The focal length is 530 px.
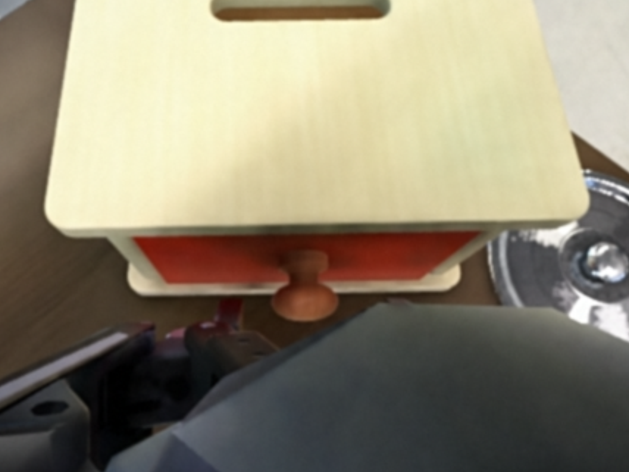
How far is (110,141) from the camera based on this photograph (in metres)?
0.143

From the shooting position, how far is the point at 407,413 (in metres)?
0.033

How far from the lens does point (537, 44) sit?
0.544 feet

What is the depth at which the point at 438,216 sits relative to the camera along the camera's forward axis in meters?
0.147

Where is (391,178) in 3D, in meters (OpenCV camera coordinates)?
(0.020, -0.017, 0.149)

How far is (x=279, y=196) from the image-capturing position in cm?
14.4

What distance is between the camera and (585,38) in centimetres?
118.8

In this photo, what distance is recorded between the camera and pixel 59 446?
80mm

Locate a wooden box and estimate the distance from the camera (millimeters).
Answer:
(299,33), 159 millimeters

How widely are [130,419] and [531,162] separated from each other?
4.84 inches

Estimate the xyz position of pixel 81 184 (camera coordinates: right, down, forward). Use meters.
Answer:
(-0.064, -0.015, 0.139)

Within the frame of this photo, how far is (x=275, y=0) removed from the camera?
168 millimetres
